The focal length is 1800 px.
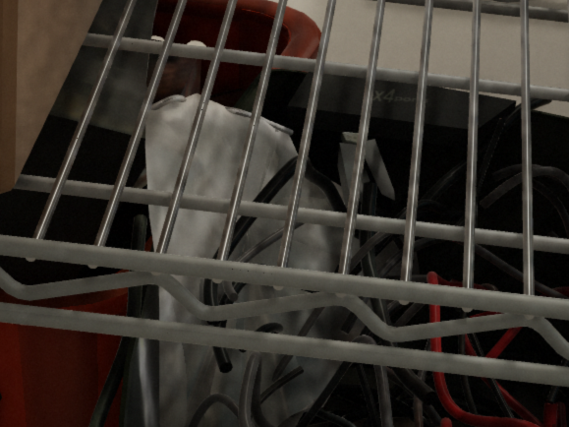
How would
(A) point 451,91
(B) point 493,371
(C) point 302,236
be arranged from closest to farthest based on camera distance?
(B) point 493,371, (C) point 302,236, (A) point 451,91

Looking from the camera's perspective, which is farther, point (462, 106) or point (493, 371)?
point (462, 106)

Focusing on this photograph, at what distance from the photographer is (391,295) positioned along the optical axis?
1.863 ft

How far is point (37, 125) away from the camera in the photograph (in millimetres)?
625

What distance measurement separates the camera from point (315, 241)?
777 millimetres

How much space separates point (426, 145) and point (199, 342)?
289 millimetres

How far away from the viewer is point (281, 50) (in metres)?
1.001

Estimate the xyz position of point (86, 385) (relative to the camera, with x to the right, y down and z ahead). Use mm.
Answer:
(-90, 78, 819)

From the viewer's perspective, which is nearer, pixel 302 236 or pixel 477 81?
pixel 477 81

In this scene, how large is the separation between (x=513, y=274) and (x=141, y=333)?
243mm

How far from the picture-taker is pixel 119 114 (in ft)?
2.602

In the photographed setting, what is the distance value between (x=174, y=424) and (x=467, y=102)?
21.8 centimetres

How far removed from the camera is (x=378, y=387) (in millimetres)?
663

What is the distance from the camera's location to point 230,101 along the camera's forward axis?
103.6 centimetres

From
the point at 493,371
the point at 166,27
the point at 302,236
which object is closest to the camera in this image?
the point at 493,371

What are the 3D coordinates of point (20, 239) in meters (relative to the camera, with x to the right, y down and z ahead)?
(-0.084, 0.008, 0.575)

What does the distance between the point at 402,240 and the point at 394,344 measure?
4.66 inches

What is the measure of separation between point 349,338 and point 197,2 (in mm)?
310

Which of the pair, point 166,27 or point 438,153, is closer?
point 438,153

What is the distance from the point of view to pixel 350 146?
2.602ft

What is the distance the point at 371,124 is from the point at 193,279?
0.483ft

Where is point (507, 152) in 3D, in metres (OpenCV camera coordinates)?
(0.105, -0.028, 0.839)

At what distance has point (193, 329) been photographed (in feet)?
1.916
